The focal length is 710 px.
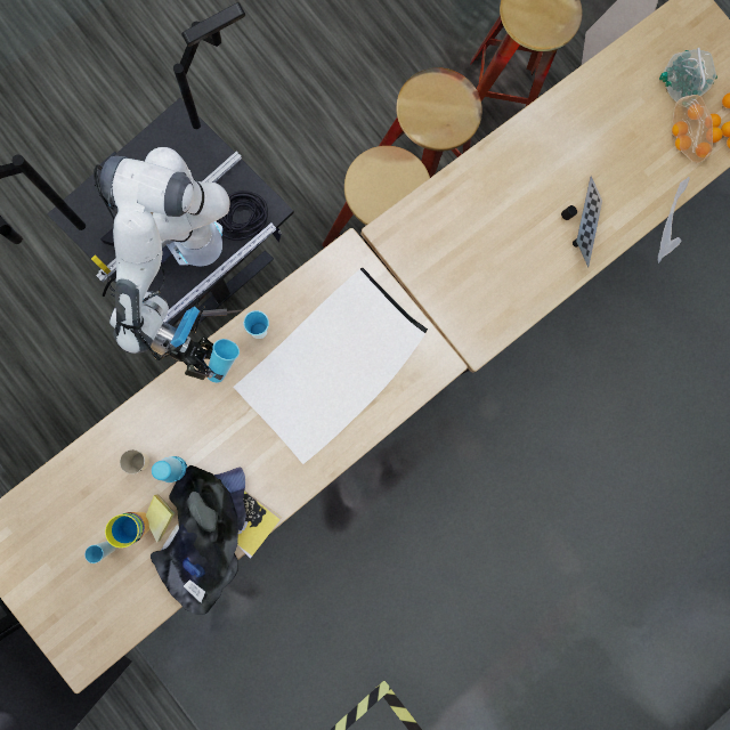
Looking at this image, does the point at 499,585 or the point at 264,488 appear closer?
the point at 264,488

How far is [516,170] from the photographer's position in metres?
2.43

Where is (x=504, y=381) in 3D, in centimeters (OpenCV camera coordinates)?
(65.9, 7.8, 336.0)

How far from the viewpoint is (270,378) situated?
2267 mm

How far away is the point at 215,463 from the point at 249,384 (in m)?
0.27

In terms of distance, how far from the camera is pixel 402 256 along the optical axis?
92.83 inches

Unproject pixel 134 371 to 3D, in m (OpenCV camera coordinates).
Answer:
(-1.050, 0.029, 3.240)

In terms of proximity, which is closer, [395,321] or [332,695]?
[395,321]

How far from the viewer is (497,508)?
3288mm

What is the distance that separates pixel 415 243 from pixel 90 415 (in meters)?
1.75

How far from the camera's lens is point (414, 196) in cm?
238.8

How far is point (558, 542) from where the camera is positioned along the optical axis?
3.29 metres

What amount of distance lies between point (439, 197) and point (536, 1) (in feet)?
3.59

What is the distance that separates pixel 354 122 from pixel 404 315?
1525 millimetres

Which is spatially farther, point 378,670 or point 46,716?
point 378,670

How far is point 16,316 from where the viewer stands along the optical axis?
10.599 feet

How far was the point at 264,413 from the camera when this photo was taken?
7.382ft
